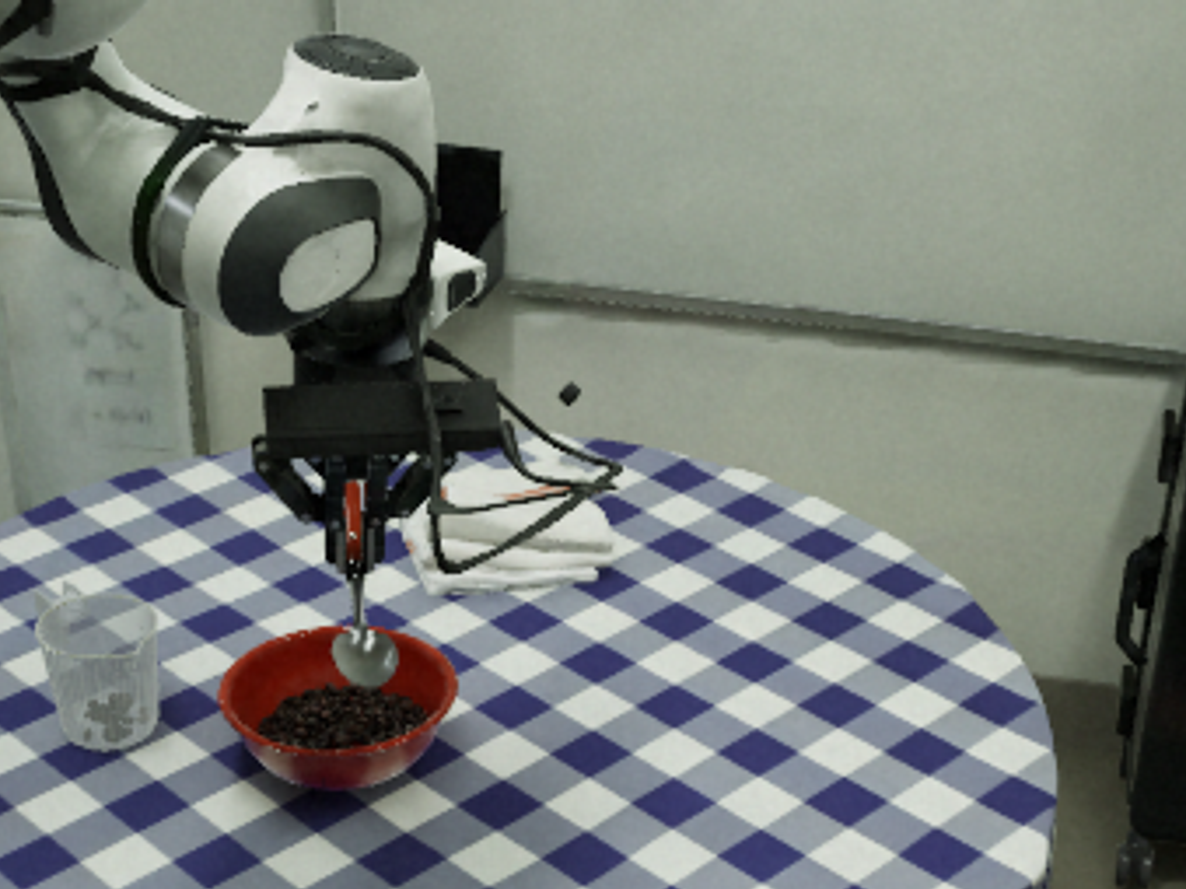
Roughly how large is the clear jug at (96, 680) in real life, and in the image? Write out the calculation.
Physical size ≈ 11.0 cm
Endpoints: (96, 595), (96, 748)
Apparent size = 748 − 595 = 153 px
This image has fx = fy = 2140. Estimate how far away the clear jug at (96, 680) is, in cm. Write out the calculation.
Distance from the camera = focal length × physical size / apparent size = 2140 × 11.0 / 153 = 153.9 cm
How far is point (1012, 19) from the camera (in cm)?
236.0
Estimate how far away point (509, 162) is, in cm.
258.6
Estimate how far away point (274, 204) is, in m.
1.11
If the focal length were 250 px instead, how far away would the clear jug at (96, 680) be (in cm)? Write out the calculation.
Distance from the camera = focal length × physical size / apparent size = 250 × 11.0 / 153 = 18.0 cm
